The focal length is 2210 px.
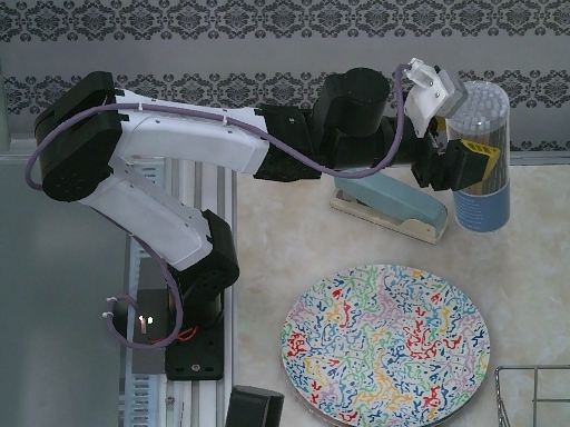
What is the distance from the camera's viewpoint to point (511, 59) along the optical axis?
9.355ft

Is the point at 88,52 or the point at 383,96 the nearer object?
the point at 383,96

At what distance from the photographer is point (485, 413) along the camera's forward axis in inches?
103.59

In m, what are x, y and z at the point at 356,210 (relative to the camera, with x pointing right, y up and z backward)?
(0.092, 0.004, -2.827)

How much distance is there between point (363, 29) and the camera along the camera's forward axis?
2807 mm

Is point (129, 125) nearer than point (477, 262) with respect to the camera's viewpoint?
Yes

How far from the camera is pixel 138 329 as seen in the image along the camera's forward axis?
2715 mm

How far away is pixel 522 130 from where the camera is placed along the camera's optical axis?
2.952 metres

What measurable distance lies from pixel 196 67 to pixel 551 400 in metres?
0.652

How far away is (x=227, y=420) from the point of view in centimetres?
229.4

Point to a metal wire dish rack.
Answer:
(568, 367)

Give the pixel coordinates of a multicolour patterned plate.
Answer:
(343, 357)

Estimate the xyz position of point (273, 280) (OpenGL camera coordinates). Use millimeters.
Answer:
(-15, -84, -2767)

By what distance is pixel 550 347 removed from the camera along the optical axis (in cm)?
269.6

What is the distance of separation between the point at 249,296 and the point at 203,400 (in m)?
0.170

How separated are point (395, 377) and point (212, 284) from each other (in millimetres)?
249

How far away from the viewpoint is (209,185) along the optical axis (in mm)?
2874

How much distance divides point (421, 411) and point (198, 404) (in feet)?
0.873
